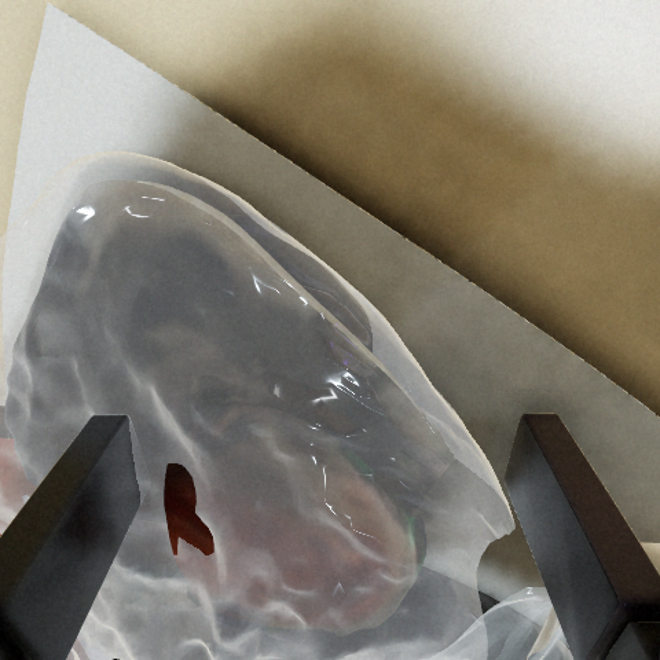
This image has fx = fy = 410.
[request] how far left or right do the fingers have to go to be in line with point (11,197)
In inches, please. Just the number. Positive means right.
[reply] -3.3
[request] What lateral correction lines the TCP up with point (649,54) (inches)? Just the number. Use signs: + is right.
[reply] 2.2
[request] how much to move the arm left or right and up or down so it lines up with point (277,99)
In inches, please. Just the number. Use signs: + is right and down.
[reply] -0.4, -2.6
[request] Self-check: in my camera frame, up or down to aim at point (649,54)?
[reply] up
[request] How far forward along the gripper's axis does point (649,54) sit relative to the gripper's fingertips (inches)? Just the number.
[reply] 0.3
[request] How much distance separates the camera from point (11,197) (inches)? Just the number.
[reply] 4.3
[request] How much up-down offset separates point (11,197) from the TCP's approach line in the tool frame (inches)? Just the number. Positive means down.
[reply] -1.7
